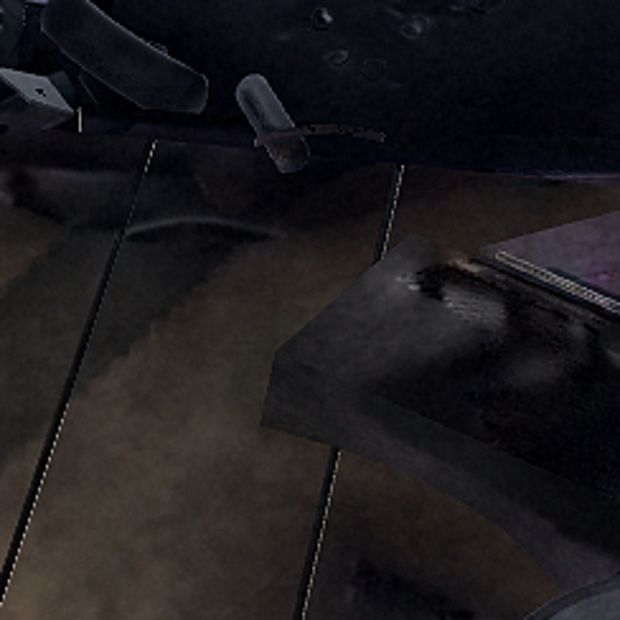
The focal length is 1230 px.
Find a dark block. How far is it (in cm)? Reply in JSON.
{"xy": [458, 387], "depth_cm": 66.9}
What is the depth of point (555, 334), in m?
0.68
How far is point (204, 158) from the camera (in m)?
0.87
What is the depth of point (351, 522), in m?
0.73
